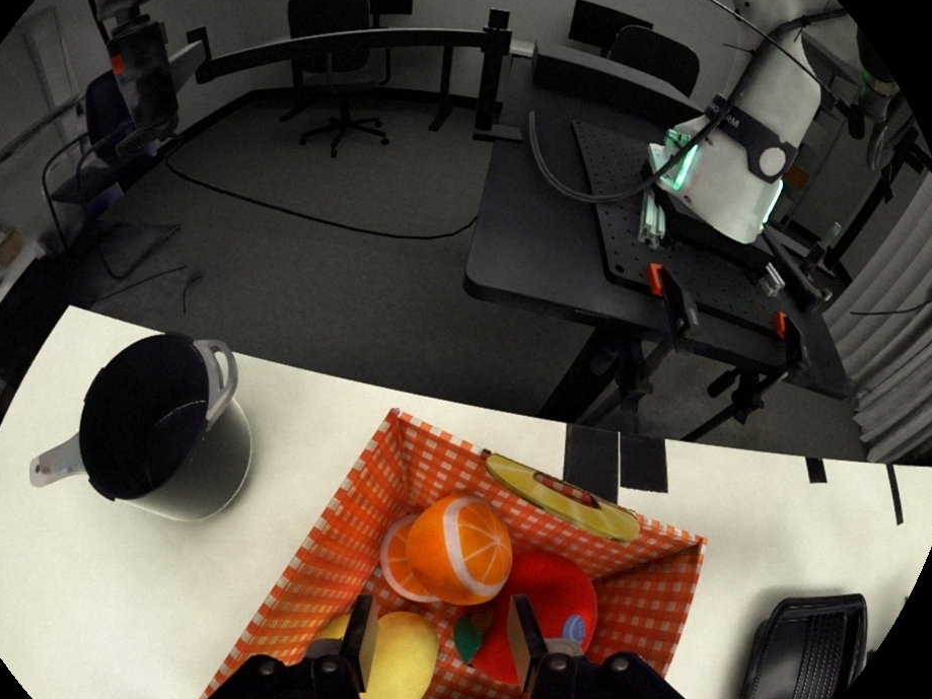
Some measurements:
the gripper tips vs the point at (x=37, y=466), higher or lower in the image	lower
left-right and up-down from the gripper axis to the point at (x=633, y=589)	right by 109 mm; down by 31 mm
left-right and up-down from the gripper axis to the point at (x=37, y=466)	left by 293 mm; up by 21 mm
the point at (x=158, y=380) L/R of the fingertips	left
